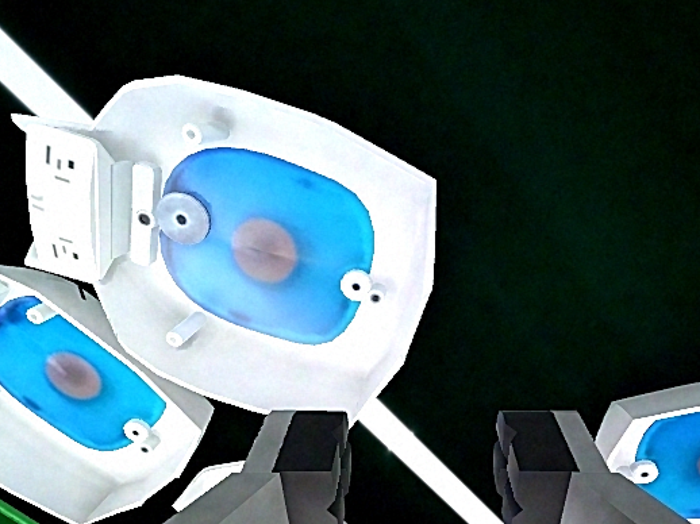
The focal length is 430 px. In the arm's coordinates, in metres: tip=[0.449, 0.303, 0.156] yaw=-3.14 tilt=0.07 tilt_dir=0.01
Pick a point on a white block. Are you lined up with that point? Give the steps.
White block: at (62, 203)
Where the gripper would land: (431, 304)
Gap right in the image ≈ -0.100 m
Gap up in the image ≈ 0.037 m
Image right, in the arm's axes = (cos(yaw), sin(yaw)) = (cos(-3.14), sin(-3.14)) = (-1.000, -0.002)
Image up, in the arm's axes = (-sin(yaw), cos(yaw)) = (0.002, -1.000)
Move = gap right * image right + gap up * image up = -0.100 * (-1.000, -0.002) + 0.037 * (0.002, -1.000) = (0.100, -0.037) m
New position = tip + move = (0.449, 0.303) + (0.100, -0.037) = (0.549, 0.266) m
Distance to move = sqrt(0.100^2 + (-0.037)^2) = 0.107 m
Lined up (within 0.02 m)? 0.107 >= 0.02, so no
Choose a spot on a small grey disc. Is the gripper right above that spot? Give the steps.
Small grey disc: at (184, 207)
Where the gripper would land: (431, 304)
Gap right in the image ≈ -0.074 m
Gap up in the image ≈ 0.033 m
Image right, in the arm's axes = (cos(yaw), sin(yaw)) = (cos(-3.14), sin(-3.14)) = (-1.000, -0.002)
Image up, in the arm's axes = (-sin(yaw), cos(yaw)) = (0.002, -1.000)
Move = gap right * image right + gap up * image up = -0.074 * (-1.000, -0.002) + 0.033 * (0.002, -1.000) = (0.074, -0.033) m
New position = tip + move = (0.449, 0.303) + (0.074, -0.033) = (0.523, 0.270) m
Distance to move = sqrt(0.074^2 + (-0.033)^2) = 0.081 m
Lined up (within 0.02 m)? 0.081 >= 0.02, so no
